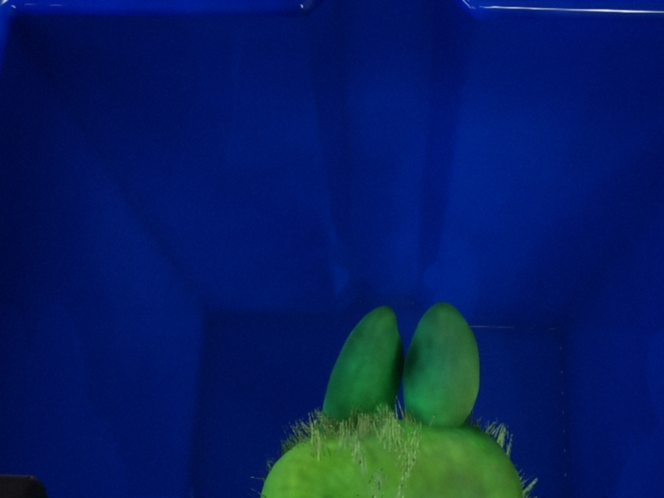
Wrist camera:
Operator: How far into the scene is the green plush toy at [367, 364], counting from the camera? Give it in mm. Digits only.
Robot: 156
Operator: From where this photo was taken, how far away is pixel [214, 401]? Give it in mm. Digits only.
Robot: 245
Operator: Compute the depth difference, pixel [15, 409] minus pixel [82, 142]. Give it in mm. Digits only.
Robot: -25
